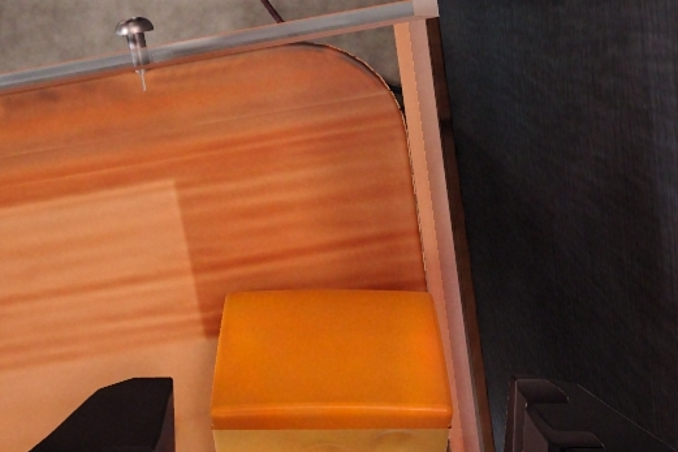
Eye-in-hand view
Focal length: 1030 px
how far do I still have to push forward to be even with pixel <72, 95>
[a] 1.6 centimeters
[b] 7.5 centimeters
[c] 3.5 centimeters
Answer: [c]
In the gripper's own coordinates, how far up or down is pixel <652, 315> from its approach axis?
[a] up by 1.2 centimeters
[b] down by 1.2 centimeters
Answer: [b]
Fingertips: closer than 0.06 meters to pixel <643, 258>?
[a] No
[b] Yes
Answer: [a]
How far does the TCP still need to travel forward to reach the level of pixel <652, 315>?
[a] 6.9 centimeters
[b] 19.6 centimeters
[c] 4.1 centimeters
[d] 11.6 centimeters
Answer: [d]
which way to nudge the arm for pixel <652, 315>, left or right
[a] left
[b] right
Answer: [b]
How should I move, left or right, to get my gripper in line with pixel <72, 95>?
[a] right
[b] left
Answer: [b]
